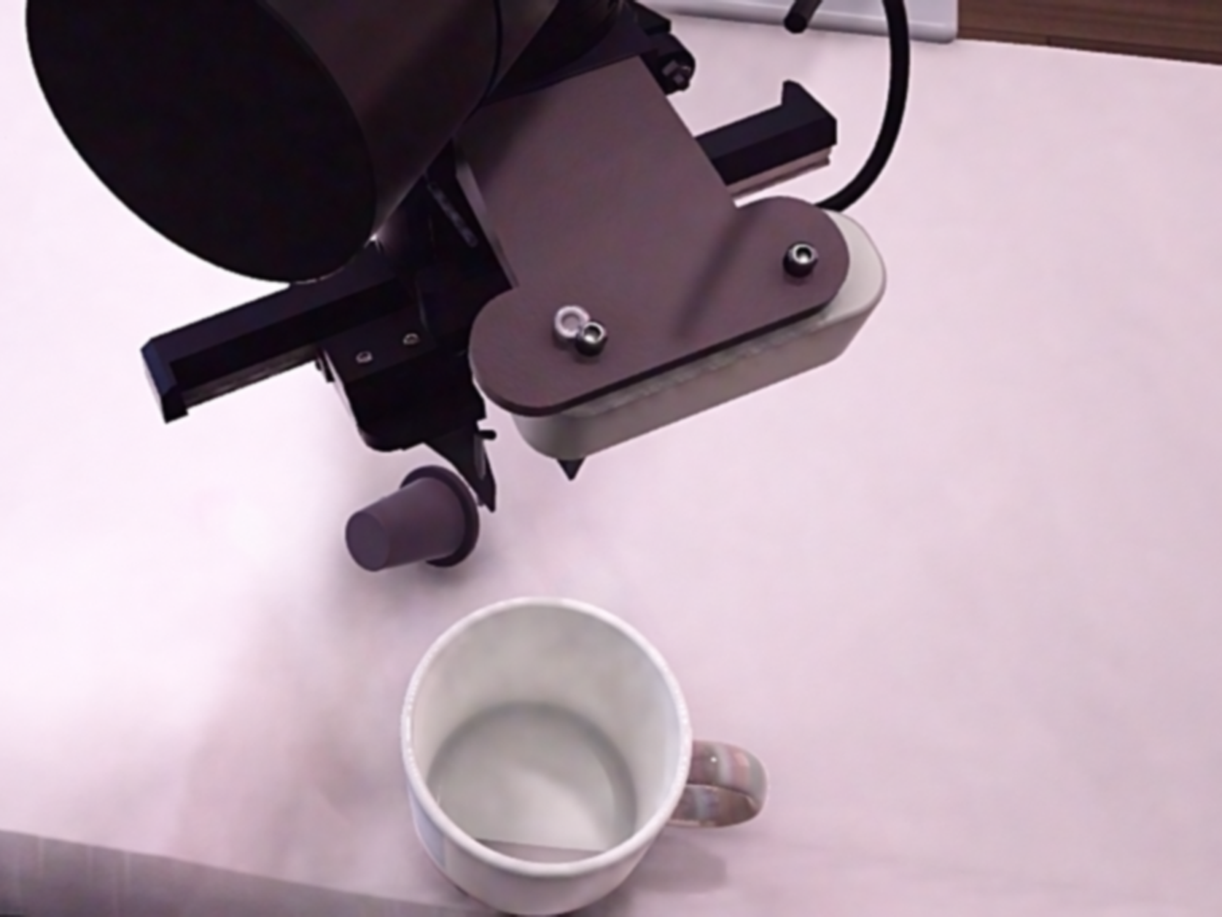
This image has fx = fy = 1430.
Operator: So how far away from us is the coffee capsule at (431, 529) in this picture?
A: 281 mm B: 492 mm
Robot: B
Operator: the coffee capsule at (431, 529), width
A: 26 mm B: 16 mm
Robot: A
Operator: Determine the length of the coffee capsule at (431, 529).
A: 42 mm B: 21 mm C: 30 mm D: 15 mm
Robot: A
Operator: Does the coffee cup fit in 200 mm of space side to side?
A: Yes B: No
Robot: A
